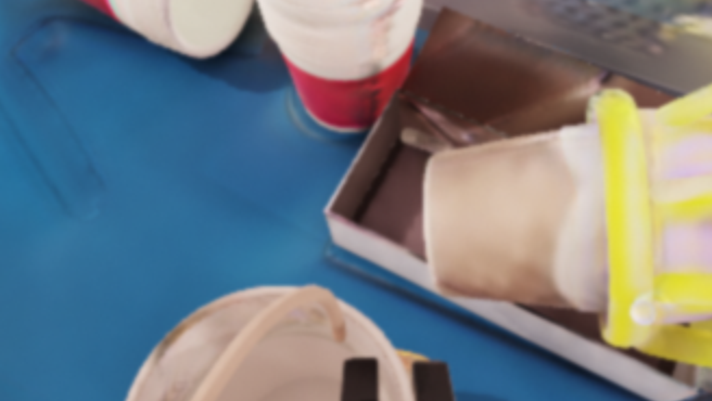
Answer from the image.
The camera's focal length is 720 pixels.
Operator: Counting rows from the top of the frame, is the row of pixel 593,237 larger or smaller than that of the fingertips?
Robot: Smaller
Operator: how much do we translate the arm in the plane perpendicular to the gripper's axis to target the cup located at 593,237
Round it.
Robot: 7 centimetres to the right / 0 centimetres up
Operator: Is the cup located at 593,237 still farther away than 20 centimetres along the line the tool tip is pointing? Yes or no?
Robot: No
